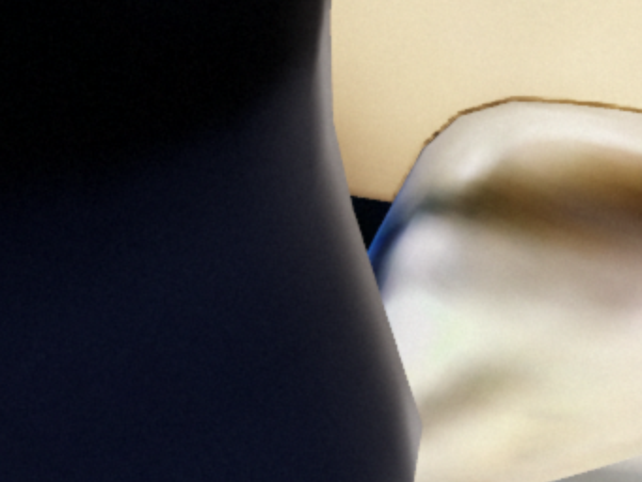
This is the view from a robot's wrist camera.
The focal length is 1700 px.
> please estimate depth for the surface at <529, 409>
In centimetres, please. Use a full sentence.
From where the picture was taken, the surface at <529, 409> is about 23.7 cm away.
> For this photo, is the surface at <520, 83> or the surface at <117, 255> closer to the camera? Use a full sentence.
Of the two, the surface at <520, 83> and the surface at <117, 255>, the one nearest the camera is the surface at <117, 255>.
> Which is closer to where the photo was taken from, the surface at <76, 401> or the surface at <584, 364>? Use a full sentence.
Between the surface at <76, 401> and the surface at <584, 364>, the one more in the foreground is the surface at <76, 401>.
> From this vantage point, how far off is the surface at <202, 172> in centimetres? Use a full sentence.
The camera is separated from the surface at <202, 172> by 14.0 cm.
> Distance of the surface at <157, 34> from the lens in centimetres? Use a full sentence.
Seen from the camera, the surface at <157, 34> lies at a depth of 12.4 cm.
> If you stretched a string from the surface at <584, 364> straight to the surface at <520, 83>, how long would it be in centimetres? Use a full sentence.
Between the surface at <584, 364> and the surface at <520, 83>, the distance is 4.5 cm.
